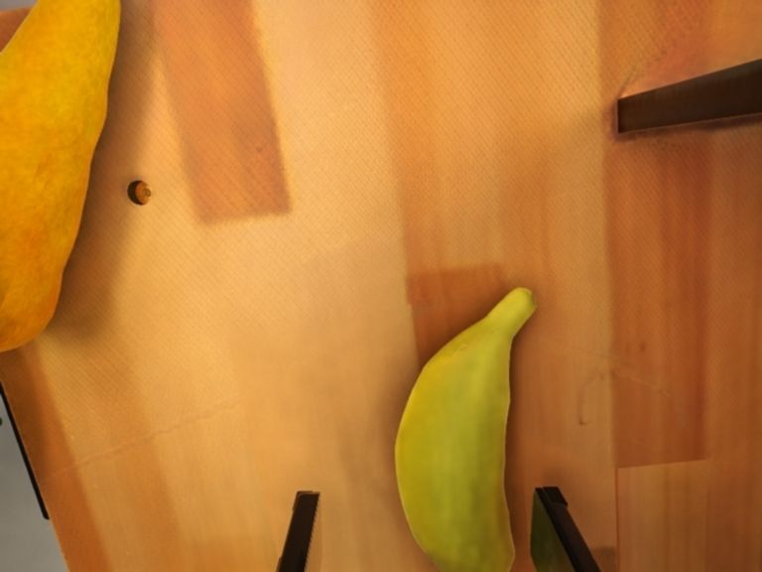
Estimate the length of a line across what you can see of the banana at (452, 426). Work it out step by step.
True size ≈ 3.0 cm
Opposite edges: (400, 422), (505, 431)
Size in the image = √((505 − 400)² + (431 − 422)²) = 105 px
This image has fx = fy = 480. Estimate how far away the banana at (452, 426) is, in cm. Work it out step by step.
Distance from the camera = focal length × true size / size in the image = 480 × 3.0 / 105 = 13.7 cm
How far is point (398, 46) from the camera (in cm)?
13.1
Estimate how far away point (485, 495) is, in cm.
13.6
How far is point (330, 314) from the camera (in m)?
0.150
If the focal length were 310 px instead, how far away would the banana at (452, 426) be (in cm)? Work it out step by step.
Distance from the camera = focal length × true size / size in the image = 310 × 3.0 / 105 = 8.9 cm
